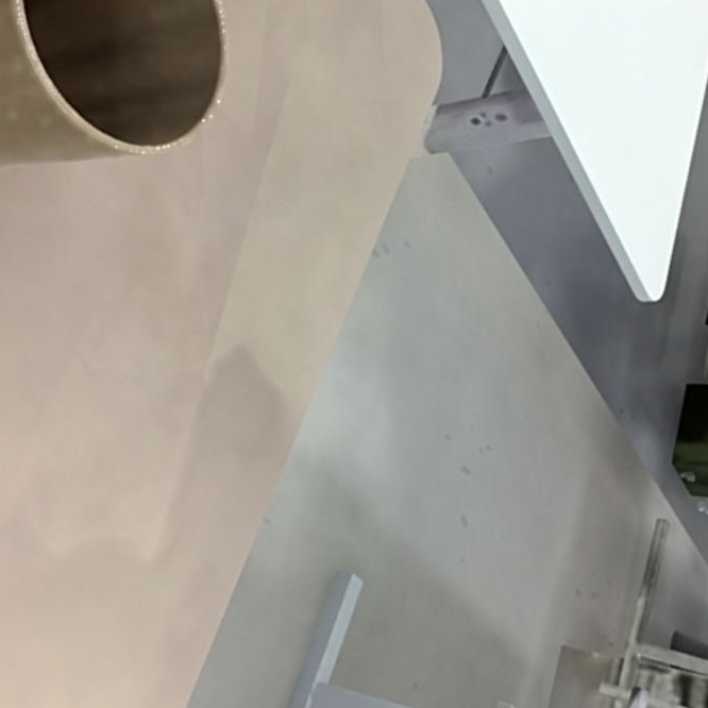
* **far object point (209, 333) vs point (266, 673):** Point (266, 673).
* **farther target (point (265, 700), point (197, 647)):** Point (265, 700).
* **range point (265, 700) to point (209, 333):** 155.5 centimeters.
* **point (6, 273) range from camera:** 42.6 centimeters.
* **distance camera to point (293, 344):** 59.5 centimeters.
